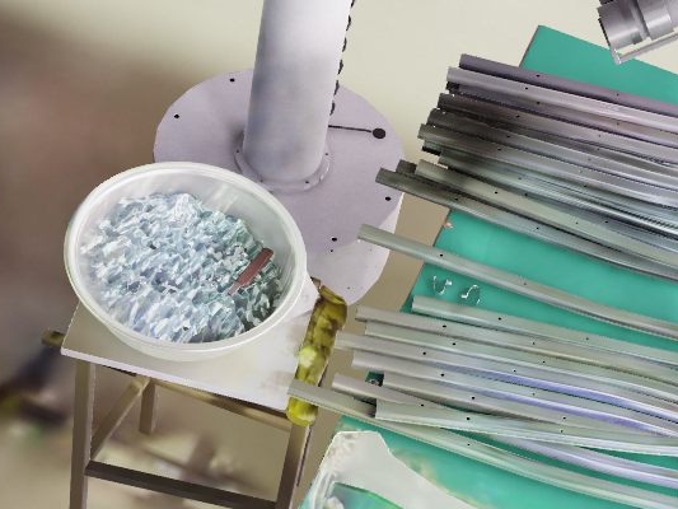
Point (536, 330) lies at roughly 2.86 meters from the camera.
In this image, the depth of point (646, 420) is roughly 2.78 meters.
Checking point (388, 354) against point (531, 60), the one with less depth is point (388, 354).
The camera sees point (617, 250) at a depth of 2.99 meters.
The distance from point (617, 250) to point (646, 420) is 0.34 meters.
